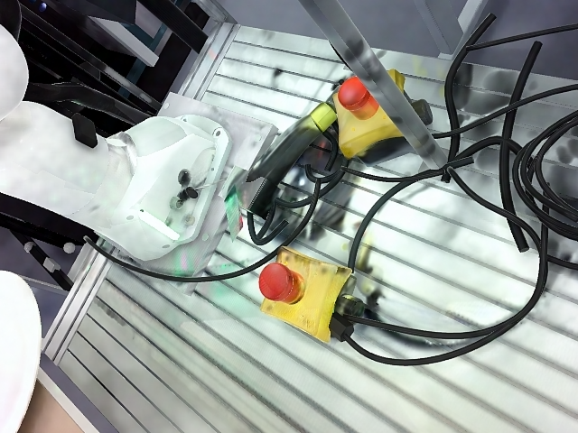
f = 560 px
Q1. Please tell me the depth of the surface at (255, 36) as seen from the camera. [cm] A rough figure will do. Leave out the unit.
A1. 85

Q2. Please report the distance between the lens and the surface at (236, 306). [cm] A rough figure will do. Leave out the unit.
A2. 69

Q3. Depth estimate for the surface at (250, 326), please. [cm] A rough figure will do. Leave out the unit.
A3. 67

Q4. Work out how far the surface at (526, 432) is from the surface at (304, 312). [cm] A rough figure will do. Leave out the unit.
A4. 23

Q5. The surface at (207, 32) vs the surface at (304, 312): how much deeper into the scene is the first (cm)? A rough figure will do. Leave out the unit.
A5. 163

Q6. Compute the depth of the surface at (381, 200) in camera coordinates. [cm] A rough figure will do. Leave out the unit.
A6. 61

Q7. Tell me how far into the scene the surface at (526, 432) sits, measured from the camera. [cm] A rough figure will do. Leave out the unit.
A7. 48

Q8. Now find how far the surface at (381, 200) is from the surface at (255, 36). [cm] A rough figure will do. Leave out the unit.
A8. 38

